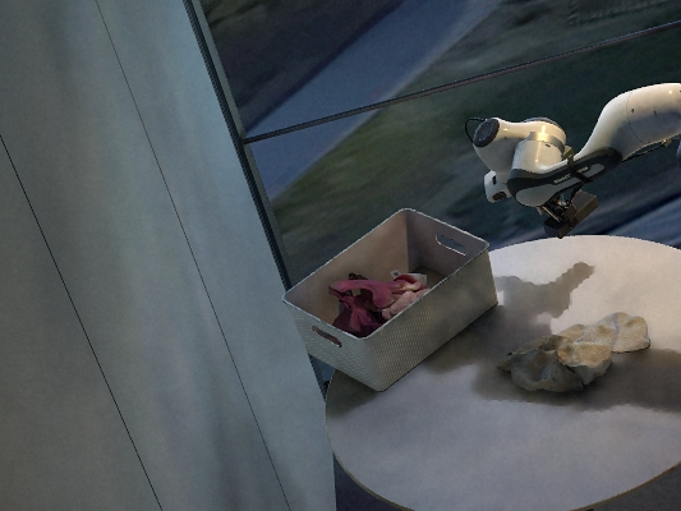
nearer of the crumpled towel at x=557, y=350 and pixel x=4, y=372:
Pixel x=4, y=372.
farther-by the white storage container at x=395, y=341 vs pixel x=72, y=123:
2 ft.
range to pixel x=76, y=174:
11 ft.
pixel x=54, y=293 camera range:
10 ft.
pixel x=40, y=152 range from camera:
10 ft.
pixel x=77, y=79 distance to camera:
12 ft.
